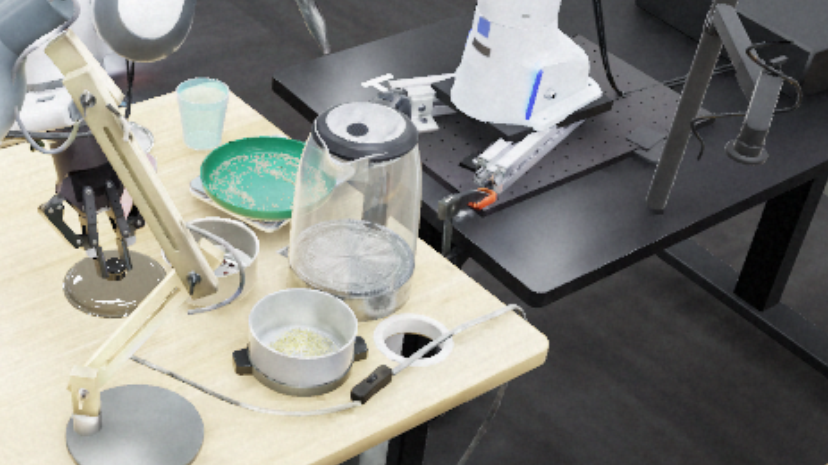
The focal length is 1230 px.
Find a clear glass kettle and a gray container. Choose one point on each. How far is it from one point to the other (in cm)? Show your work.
Clear glass kettle: pixel (358, 186), depth ~ 137.6 cm
Gray container: pixel (294, 303), depth ~ 144.9 cm
Gap across the image ~ 14.6 cm
Depth gap = 144.9 - 137.6 = 7.3 cm
Straight-line distance = sqrt(gap across the image**2 + depth gap**2) = sqrt(14.6**2 + 7.3**2) = 16.3 cm
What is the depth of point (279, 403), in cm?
137.7
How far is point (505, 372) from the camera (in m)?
1.44
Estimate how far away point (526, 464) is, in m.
2.40
